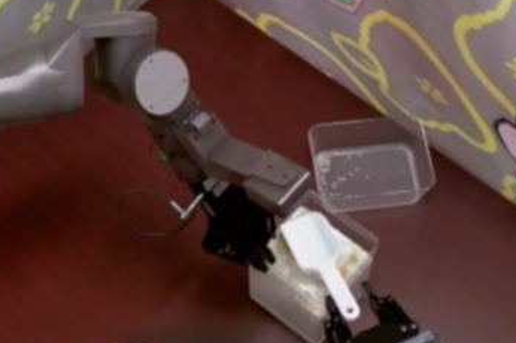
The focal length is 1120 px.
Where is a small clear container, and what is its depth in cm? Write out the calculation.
Location: (397, 184)
Opposite edges: (314, 170), (429, 157)
Span in the image = sqrt((429 - 314)**2 + (170 - 157)**2) = 116 px
True span ~ 14.2 cm
Depth = focal length * true span / span in the image = 1120 * 14.2 / 116 = 137.1 cm
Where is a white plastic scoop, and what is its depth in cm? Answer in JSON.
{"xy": [322, 254], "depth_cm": 122.0}
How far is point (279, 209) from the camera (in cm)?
100.1
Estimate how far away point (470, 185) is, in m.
1.380
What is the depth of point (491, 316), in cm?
129.7
